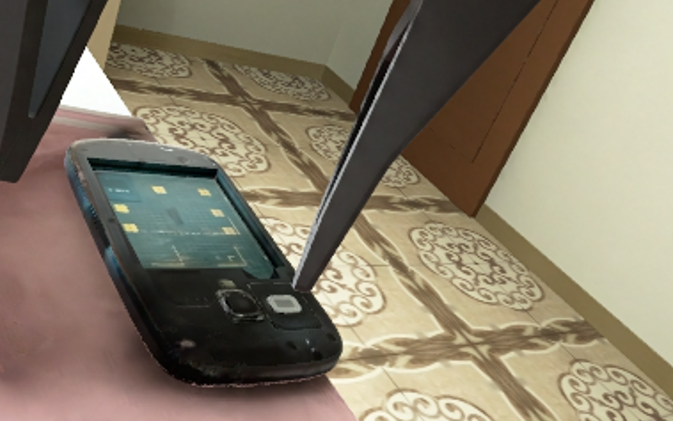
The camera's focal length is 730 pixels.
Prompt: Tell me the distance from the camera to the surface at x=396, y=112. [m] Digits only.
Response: 0.141

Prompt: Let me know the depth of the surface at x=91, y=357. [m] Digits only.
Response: 0.186

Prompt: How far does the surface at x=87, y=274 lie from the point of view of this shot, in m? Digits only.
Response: 0.215

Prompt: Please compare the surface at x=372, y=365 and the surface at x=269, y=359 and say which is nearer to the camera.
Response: surface at x=269, y=359

